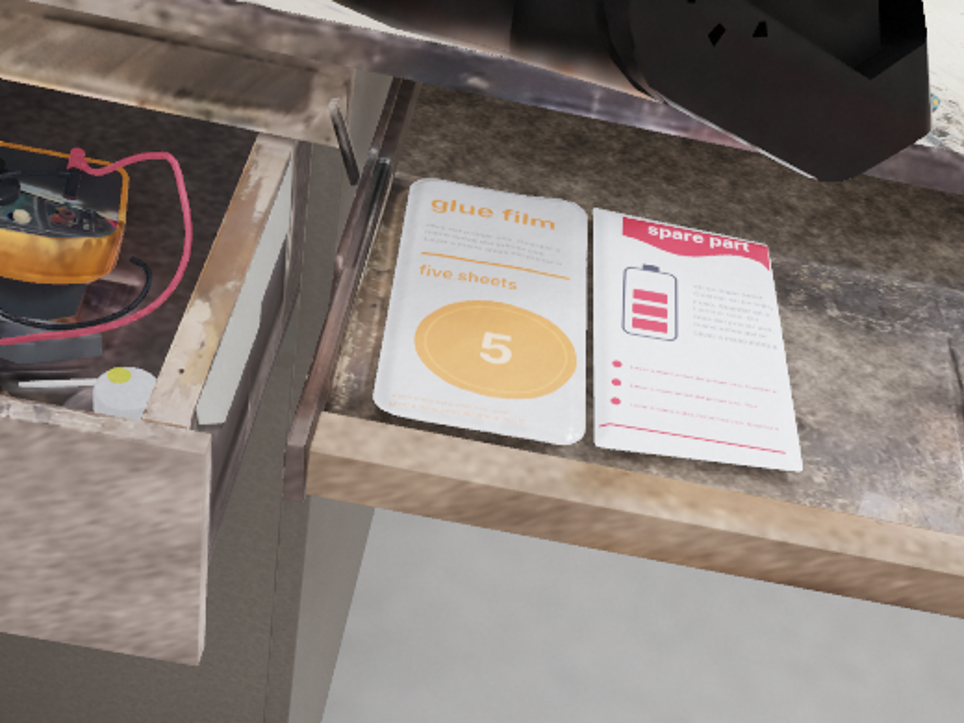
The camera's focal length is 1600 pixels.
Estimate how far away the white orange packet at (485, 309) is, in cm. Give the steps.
True size ~ 8.9 cm
Endpoints: (391, 293), (585, 326)
Size in the image = sqrt((585 - 391)**2 + (326 - 293)**2) = 197 px
Depth = focal length * true size / size in the image = 1600 * 8.9 / 197 = 72.3 cm
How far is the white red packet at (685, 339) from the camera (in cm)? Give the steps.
True size ~ 9.1 cm
Endpoints: (593, 339), (781, 339)
Size in the image = 781 - 593 = 188 px
Depth = focal length * true size / size in the image = 1600 * 9.1 / 188 = 77.4 cm
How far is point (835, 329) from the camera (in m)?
0.78
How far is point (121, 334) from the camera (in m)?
0.85
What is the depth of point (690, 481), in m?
0.69
